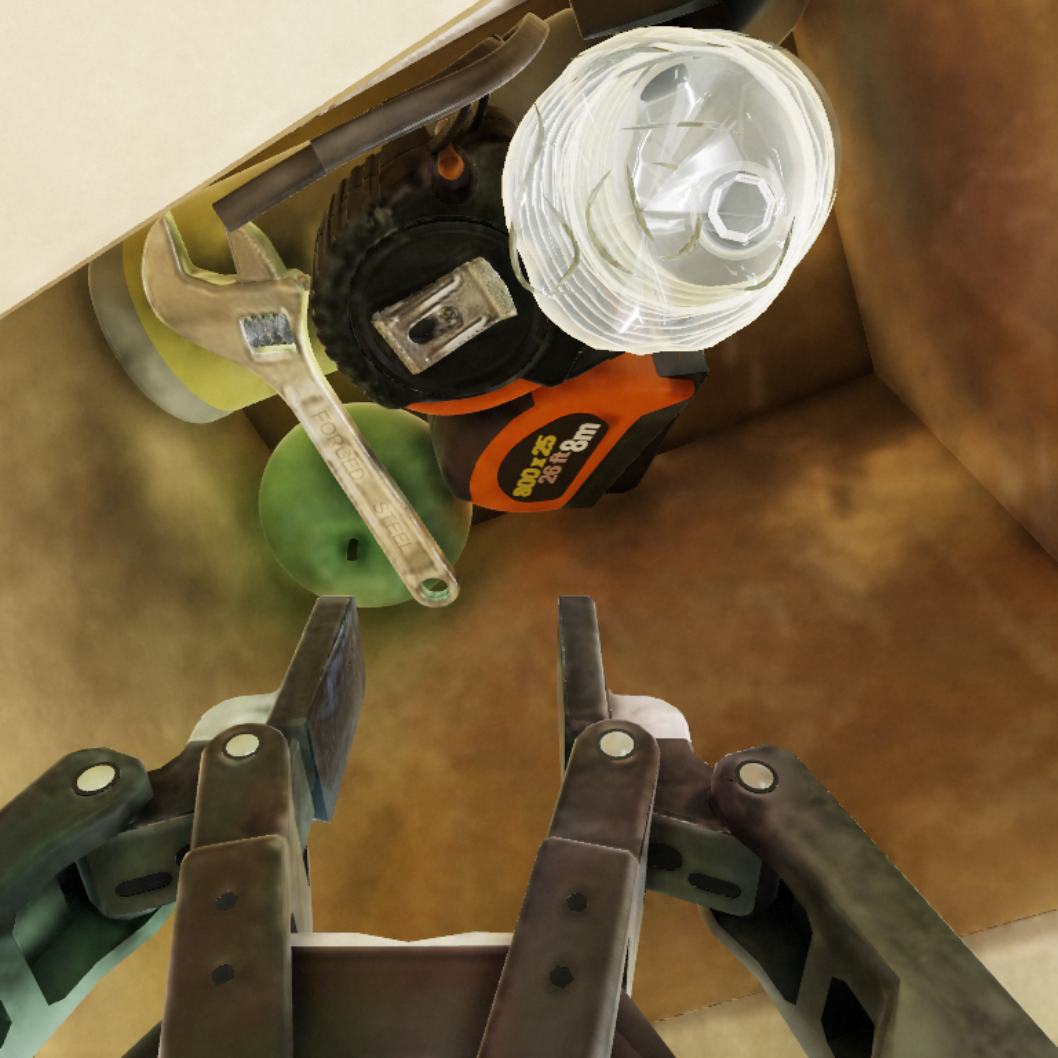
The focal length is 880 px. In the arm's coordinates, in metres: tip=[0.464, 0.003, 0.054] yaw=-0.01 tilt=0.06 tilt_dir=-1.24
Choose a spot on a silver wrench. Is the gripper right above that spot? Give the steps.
Silver wrench: at (262, 291)
Where the gripper would land: (475, 398)
Gap right in the image ≈ -0.057 m
Gap up in the image ≈ 0.034 m
Image right, in the arm's axes = (cos(yaw), sin(yaw)) = (cos(-0.01), sin(-0.01)) = (1.000, -0.010)
Image up, in the arm's axes = (-sin(yaw), cos(yaw)) = (0.010, 1.000)
Move = gap right × image right + gap up × image up = -0.057 × (1.000, -0.010) + 0.034 × (0.010, 1.000) = (-0.057, 0.035) m
Goal = tip + move = (0.464, 0.003) + (-0.057, 0.035) = (0.407, 0.038) m
Distance to move = √((-0.057)² + 0.035²) = 0.067 m
Lined up (within 0.02 m)? 0.067 ≥ 0.02, so no
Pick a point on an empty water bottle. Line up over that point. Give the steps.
Empty water bottle: at (641, 131)
Where the gripper would land: (475, 398)
Gap right in the image ≈ 0.034 m
Gap up in the image ≈ 0.083 m
Image right, in the arm's axes = (cos(yaw), sin(yaw)) = (cos(-0.01), sin(-0.01)) = (1.000, -0.010)
Image up, in the arm's axes = (-sin(yaw), cos(yaw)) = (0.010, 1.000)
Move = gap right × image right + gap up × image up = 0.034 × (1.000, -0.010) + 0.083 × (0.010, 1.000) = (0.035, 0.083) m
Goal = tip + move = (0.464, 0.003) + (0.035, 0.083) = (0.499, 0.086) m
Distance to move = √(0.035² + 0.083²) = 0.090 m
Lined up to begin with (within 0.02 m)? 0.090 ≥ 0.02, so no
